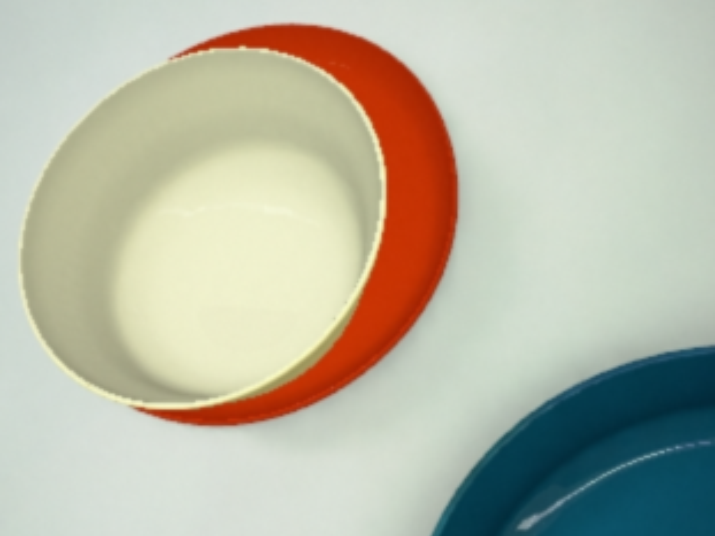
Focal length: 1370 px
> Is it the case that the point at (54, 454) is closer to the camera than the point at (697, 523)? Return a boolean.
false
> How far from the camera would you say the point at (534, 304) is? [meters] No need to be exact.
0.29
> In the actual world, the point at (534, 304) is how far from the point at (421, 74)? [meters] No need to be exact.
0.07
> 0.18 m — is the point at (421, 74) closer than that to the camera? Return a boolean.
false
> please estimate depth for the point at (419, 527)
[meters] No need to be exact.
0.27
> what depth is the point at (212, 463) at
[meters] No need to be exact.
0.29
